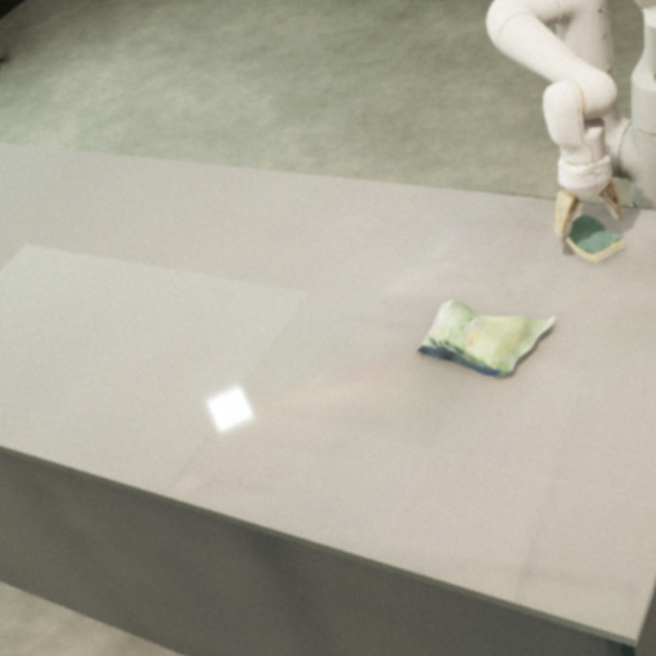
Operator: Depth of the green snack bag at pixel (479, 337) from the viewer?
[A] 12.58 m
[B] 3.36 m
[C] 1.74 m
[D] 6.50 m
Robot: [C]
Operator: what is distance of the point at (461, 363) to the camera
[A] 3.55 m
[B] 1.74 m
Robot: [B]
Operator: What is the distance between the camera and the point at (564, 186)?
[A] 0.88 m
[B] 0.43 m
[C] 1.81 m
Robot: [C]
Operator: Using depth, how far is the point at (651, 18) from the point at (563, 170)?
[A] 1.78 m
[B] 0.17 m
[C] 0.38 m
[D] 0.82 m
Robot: [C]
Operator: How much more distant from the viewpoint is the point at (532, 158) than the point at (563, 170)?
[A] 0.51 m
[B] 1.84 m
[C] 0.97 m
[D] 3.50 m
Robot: [B]
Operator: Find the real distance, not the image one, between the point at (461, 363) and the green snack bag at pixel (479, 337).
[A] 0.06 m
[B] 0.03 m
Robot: [A]
